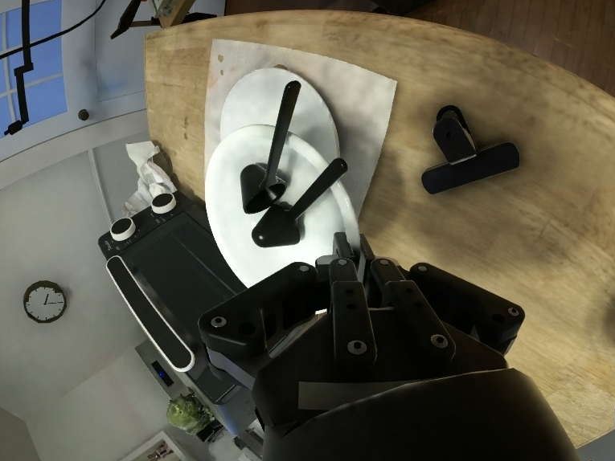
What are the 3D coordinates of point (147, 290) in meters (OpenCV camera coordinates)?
(-0.216, 0.081, 0.325)

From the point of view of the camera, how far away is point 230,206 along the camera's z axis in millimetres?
224

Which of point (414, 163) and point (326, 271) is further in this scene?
point (414, 163)

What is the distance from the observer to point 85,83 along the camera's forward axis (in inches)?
36.17

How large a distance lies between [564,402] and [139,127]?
1865mm

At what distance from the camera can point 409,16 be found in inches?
31.43

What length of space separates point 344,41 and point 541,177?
0.654 ft

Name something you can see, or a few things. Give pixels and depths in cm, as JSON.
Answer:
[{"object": "black chip clip", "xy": [463, 163], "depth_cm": 18.2}, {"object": "black scoop", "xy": [264, 236], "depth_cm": 19.2}, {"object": "green dinosaur toy", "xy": [181, 410], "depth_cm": 26.2}]

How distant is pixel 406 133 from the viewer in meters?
0.213

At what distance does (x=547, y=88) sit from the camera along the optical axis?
124mm

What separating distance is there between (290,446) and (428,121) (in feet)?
0.739

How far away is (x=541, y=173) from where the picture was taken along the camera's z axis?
15.2 cm

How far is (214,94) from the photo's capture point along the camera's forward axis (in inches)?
13.48

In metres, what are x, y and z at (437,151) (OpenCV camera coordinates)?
(0.106, -0.065, 0.203)

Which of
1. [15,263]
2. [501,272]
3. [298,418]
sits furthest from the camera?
[15,263]

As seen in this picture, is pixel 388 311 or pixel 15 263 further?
pixel 15 263

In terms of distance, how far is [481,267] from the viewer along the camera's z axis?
0.710ft

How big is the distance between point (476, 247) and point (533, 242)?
5.3 centimetres
